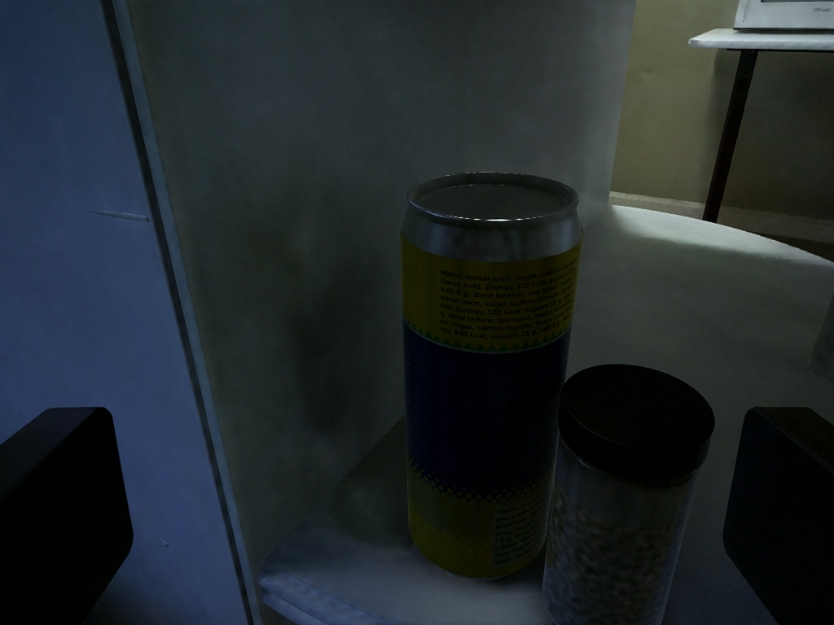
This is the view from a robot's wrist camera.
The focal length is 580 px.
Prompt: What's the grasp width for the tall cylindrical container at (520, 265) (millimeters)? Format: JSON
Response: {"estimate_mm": 54}

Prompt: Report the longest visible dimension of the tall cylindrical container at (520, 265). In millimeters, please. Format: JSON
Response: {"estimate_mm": 148}

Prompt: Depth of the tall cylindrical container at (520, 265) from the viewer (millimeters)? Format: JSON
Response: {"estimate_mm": 160}

